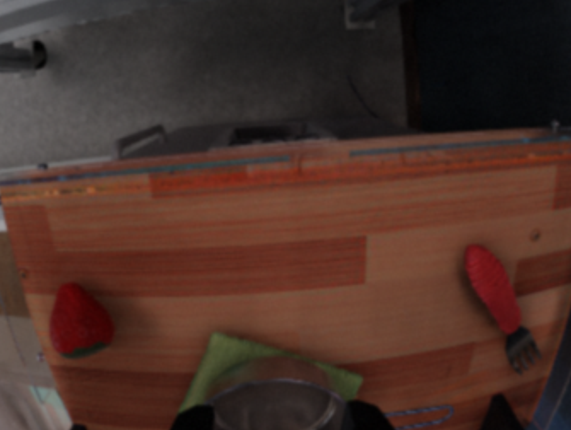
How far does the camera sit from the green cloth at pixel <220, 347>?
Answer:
232 mm
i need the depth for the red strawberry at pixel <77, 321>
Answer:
194 mm
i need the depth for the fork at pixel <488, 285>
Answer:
220 mm
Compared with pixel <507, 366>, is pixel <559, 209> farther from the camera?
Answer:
no
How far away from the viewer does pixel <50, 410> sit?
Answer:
258 mm
